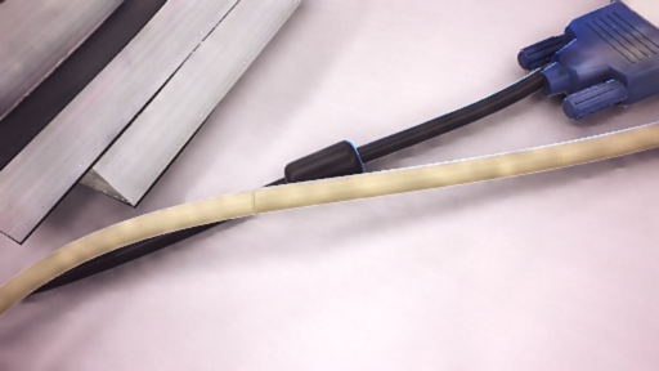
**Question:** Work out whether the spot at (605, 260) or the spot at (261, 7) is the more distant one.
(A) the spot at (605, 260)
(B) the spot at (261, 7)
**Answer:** (B) the spot at (261, 7)

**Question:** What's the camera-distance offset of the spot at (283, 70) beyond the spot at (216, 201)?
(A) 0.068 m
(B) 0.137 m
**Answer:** (A) 0.068 m

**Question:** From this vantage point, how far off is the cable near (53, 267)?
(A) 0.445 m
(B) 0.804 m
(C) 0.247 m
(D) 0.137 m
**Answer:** (D) 0.137 m

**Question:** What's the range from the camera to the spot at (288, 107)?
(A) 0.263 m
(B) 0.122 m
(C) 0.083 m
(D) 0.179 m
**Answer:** (D) 0.179 m

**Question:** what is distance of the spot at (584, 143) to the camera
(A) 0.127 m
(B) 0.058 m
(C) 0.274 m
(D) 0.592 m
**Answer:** (A) 0.127 m

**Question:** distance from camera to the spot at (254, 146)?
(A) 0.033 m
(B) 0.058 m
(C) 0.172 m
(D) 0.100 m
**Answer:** (C) 0.172 m

